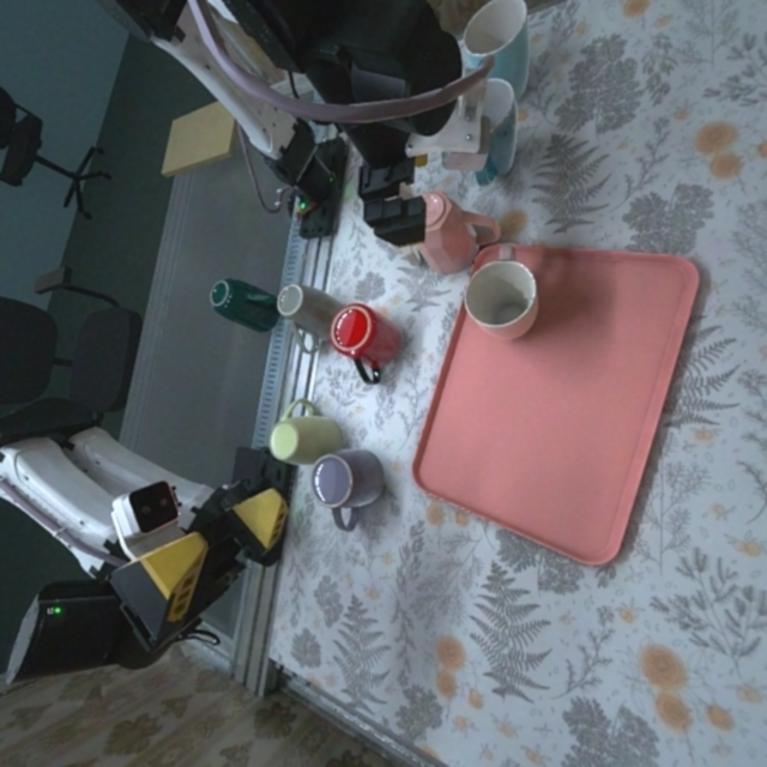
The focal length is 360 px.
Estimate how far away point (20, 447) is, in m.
0.419
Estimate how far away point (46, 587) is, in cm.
32.2
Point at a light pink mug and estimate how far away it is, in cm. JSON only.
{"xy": [511, 316], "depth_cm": 49.7}
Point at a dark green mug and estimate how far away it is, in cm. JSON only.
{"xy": [258, 312], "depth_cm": 67.2}
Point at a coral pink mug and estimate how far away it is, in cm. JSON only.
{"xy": [452, 243], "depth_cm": 48.9}
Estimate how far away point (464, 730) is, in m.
0.460
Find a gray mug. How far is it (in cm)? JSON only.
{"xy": [302, 303], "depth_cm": 56.2}
